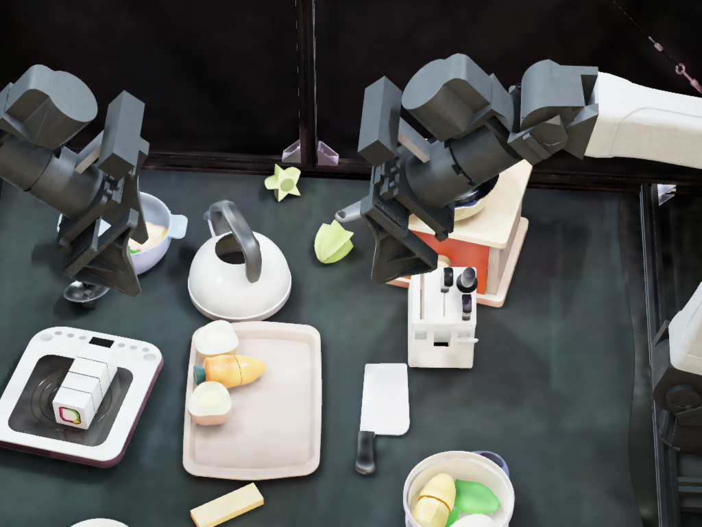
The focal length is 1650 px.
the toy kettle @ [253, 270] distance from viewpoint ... 189 cm
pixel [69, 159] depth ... 157 cm
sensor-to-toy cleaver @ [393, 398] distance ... 186 cm
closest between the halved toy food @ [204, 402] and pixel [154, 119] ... the halved toy food @ [204, 402]
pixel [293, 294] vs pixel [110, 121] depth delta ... 42 cm
